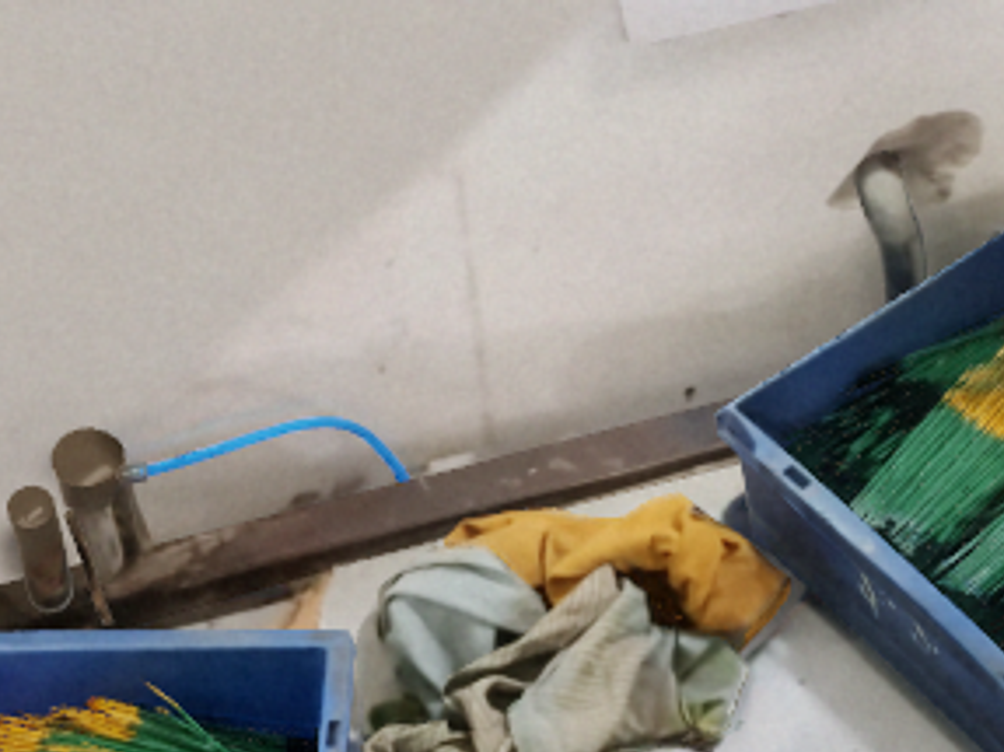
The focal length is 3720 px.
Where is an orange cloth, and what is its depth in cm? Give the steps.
Location: (725, 564)
Edges: (473, 517), (790, 592)
Size in the image = sqrt((790 - 473)^2 + (592 - 517)^2) = 326 px
Real size ≈ 23.8 cm
Distance from the camera = focal length * real size / size in the image = 3720 * 23.8 / 326 = 271.6 cm
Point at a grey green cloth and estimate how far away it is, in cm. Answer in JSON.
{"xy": [571, 687], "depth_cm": 257.2}
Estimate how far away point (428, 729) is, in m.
2.554
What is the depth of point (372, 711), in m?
2.641
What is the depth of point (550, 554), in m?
2.627
